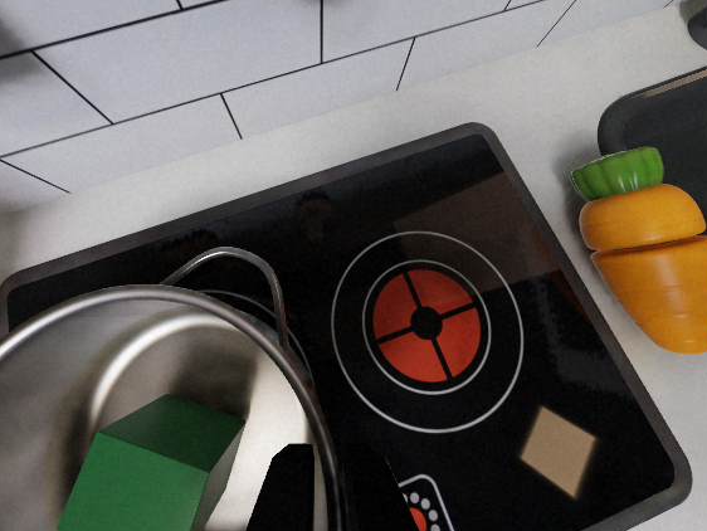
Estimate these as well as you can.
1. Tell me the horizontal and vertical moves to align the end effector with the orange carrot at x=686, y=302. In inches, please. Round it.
6 right and 2 up
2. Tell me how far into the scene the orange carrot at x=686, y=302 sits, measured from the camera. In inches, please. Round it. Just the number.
4
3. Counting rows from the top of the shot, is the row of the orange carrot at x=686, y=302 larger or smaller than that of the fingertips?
smaller
